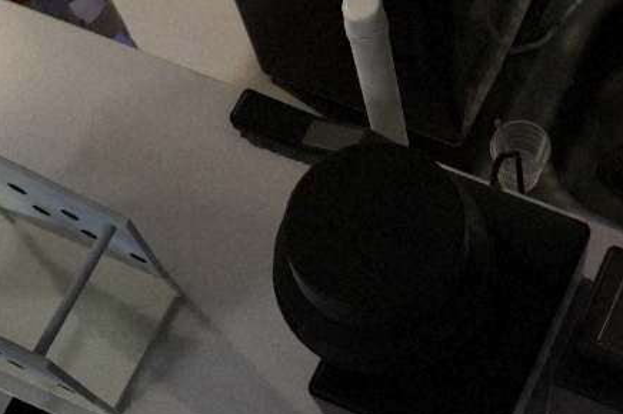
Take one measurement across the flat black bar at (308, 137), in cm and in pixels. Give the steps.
True size ≈ 4.1 cm
Endpoints: (303, 155), (316, 115)
Size in pixels = √((316 - 303)² + (155 - 115)²) = 42 px
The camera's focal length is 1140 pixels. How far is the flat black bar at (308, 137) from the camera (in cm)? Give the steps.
Depth = focal length · true size / size in pixels = 1140 · 4.1 / 42 = 111.3 cm
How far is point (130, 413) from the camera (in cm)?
106.7
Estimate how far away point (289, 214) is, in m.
0.850
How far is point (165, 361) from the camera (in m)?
1.081
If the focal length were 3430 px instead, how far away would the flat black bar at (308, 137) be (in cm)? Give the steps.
Depth = focal length · true size / size in pixels = 3430 · 4.1 / 42 = 334.8 cm
